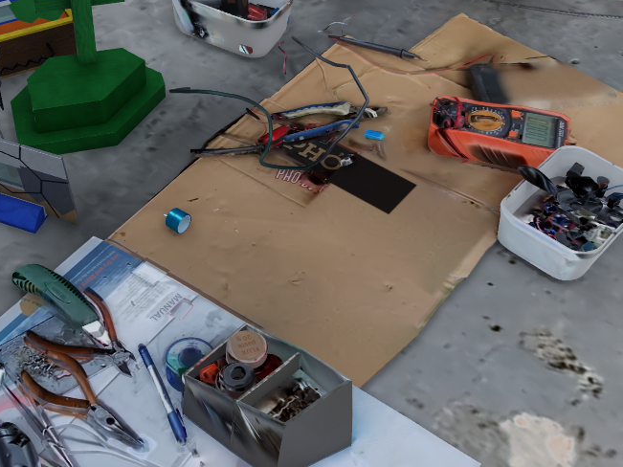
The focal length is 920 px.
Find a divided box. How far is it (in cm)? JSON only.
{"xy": [264, 440], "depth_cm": 87.1}
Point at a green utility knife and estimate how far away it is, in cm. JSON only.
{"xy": [40, 275], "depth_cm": 104.9}
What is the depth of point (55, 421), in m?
0.95
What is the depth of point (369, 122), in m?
1.27
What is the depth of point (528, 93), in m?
1.33
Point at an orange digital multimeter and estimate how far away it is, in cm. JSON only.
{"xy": [530, 140], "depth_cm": 118.9}
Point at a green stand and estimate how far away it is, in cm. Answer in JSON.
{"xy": [84, 81], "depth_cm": 121.2}
